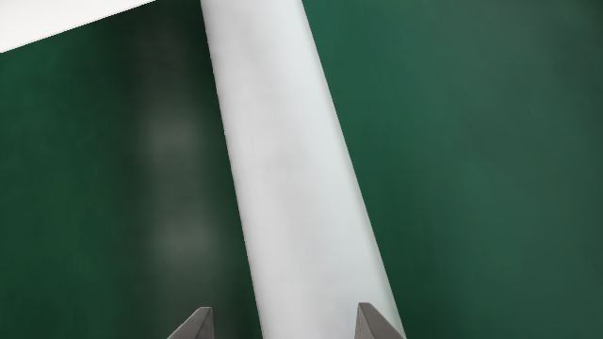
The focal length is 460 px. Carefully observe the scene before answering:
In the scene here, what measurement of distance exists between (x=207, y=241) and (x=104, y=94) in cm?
7.3

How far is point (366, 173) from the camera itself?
0.177 meters

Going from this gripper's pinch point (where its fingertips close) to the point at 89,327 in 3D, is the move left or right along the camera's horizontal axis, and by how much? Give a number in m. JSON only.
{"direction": "left", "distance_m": 0.060}

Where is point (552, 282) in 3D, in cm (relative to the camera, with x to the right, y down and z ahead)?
(8.8, 4.0, 16.1)

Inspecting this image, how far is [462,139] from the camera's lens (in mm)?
185

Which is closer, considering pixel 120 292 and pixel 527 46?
pixel 120 292

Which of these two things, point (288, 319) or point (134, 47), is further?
point (134, 47)

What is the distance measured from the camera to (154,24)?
0.192m

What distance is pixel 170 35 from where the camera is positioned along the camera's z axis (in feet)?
0.622

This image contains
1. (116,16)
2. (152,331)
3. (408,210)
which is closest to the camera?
(152,331)

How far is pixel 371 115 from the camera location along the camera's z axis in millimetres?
189

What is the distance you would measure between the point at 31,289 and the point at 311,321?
0.089 metres

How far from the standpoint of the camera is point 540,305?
158mm

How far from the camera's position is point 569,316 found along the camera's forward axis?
0.512ft

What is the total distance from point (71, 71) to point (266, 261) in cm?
11.0

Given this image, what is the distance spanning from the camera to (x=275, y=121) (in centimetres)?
17.1

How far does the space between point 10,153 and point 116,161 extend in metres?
0.038

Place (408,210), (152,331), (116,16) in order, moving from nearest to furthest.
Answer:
(152,331)
(408,210)
(116,16)

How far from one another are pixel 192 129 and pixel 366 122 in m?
0.069

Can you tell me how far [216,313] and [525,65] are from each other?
0.541 feet

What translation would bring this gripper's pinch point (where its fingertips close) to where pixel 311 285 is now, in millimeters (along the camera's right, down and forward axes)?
(7, -1, 34)

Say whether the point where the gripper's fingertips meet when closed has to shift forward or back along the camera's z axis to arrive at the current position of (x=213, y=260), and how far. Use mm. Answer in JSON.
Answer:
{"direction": "forward", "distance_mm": 38}

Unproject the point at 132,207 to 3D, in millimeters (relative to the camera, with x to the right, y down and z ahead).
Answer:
(-58, 13, 157)

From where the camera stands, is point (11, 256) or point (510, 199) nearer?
point (11, 256)

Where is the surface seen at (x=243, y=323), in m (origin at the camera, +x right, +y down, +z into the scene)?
(-0.018, 0.048, 0.142)

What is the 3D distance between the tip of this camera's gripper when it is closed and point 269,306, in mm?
31

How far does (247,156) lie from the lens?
16.5cm
